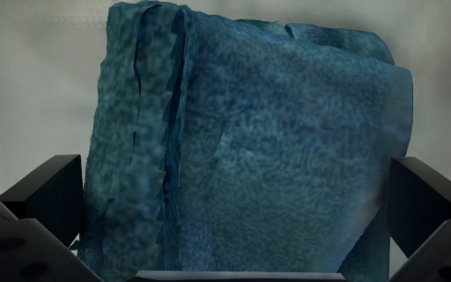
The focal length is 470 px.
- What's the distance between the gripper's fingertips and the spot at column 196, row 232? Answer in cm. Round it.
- 3 cm.
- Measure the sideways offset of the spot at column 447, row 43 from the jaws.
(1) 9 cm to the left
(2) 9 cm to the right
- (2) 9 cm to the right
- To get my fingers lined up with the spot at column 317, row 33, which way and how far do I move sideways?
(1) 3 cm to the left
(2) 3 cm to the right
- (2) 3 cm to the right
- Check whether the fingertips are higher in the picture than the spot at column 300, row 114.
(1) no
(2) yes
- (1) no
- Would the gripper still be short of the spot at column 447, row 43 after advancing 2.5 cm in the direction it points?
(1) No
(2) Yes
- (2) Yes
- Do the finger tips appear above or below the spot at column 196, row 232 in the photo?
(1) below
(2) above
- (2) above
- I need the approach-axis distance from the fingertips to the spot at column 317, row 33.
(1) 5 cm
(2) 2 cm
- (1) 5 cm
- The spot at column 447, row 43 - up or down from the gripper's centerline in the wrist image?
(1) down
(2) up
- (2) up
